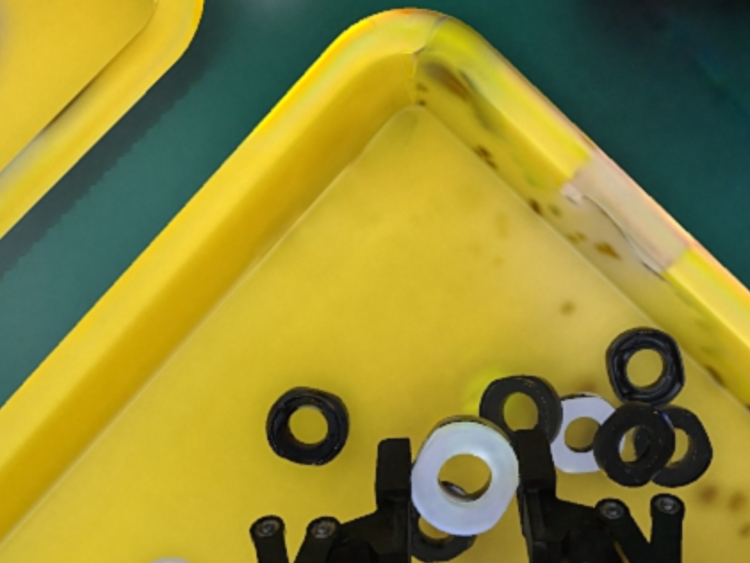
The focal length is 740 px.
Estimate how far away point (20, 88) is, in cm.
24.0
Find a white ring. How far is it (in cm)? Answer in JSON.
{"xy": [583, 408], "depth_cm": 24.2}
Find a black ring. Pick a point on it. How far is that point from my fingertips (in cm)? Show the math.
Where the fingertips would meet: pixel (463, 468), depth ≈ 18.4 cm
Black ring: pixel (330, 410), depth ≈ 24.1 cm
Ahead = object depth - fingertip depth = 24.1 - 18.4 = 5.7 cm
Right of the fingertips ≈ -4.3 cm
Down from the fingertips ≈ -0.4 cm
Total distance = sqrt(ahead^2 + right^2 + down^2) = sqrt(5.7^2 + (-4.3)^2 + (-0.4)^2) = 7.2 cm
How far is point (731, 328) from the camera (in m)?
0.224
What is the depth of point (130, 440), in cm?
25.0
